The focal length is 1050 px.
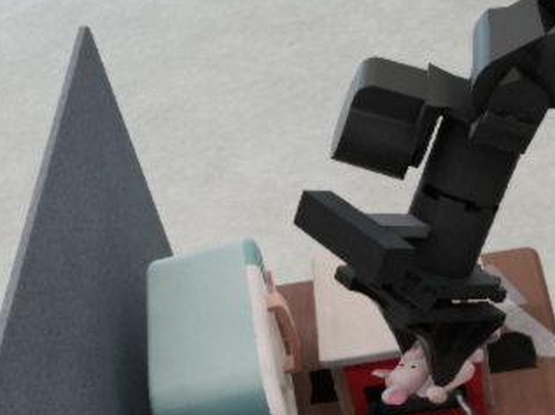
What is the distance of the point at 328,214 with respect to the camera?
70.3cm

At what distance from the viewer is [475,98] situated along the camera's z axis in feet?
2.20

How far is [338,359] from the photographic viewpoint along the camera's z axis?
2.930 feet

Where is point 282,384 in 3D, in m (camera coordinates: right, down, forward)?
(0.005, 0.165, 0.972)

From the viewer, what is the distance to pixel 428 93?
698mm

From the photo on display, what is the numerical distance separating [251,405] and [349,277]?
14.9cm

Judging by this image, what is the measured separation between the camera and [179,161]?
258.3cm

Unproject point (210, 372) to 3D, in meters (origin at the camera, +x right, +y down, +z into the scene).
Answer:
(-0.054, 0.133, 0.842)

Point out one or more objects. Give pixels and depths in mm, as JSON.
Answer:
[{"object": "pink pig plush", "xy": [414, 375], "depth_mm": 798}, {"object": "teal toy microwave", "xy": [202, 316], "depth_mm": 897}]

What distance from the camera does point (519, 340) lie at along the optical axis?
1.00 meters

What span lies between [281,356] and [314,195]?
0.31 meters

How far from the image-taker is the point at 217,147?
259.3cm

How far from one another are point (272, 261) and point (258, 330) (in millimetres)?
1342

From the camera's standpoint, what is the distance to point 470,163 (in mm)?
710
